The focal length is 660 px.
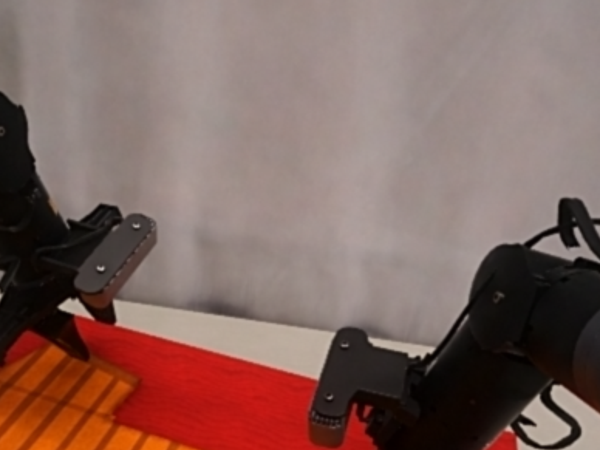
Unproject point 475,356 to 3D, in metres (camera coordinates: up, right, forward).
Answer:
(-0.073, 0.097, 0.370)

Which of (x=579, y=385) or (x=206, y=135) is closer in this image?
(x=579, y=385)

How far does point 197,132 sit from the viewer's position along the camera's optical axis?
29.43 inches

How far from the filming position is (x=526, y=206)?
2.497ft

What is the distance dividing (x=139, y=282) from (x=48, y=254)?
0.35 meters

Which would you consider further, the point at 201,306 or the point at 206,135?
the point at 201,306

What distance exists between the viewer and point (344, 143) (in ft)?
2.43

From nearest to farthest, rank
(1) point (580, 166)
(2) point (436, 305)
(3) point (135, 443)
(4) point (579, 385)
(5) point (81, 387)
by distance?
(4) point (579, 385) → (3) point (135, 443) → (5) point (81, 387) → (1) point (580, 166) → (2) point (436, 305)

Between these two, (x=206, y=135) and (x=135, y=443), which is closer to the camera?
(x=135, y=443)

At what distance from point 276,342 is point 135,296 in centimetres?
19.3

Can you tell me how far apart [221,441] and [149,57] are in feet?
1.33

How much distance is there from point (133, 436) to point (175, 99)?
36.7cm

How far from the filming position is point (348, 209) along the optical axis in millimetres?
778

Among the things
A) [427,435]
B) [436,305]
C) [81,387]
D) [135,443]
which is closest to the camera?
[427,435]

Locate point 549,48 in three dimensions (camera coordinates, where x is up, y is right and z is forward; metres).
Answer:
(0.179, 0.253, 0.678)

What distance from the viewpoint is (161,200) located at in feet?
2.59

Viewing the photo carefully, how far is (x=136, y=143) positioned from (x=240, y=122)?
0.12m

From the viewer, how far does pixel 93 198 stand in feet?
2.61

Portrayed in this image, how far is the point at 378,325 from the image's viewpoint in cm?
85.7

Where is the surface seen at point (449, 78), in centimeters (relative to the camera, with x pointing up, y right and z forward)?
(15.4, 15.6, 69.7)

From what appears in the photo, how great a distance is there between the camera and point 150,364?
0.62 m

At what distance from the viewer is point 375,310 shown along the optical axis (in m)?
0.85

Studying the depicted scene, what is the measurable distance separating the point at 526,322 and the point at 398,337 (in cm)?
54.6
